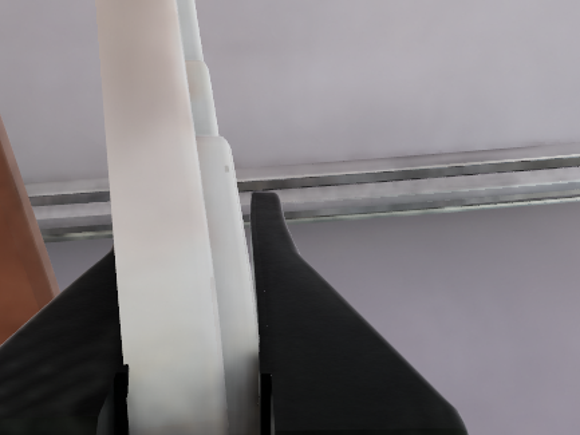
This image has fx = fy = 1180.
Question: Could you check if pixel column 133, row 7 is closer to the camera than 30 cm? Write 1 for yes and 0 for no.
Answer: 1

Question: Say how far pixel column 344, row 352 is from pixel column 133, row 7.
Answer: approximately 6.5 cm

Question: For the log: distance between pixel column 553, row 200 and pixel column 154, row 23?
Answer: approximately 58.4 cm

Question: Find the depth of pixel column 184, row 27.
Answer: approximately 20.8 cm

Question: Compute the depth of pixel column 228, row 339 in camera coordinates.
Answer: approximately 15.1 cm

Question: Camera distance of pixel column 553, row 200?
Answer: approximately 73.2 cm

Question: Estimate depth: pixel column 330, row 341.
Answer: approximately 15.3 cm

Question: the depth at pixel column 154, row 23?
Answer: approximately 17.7 cm

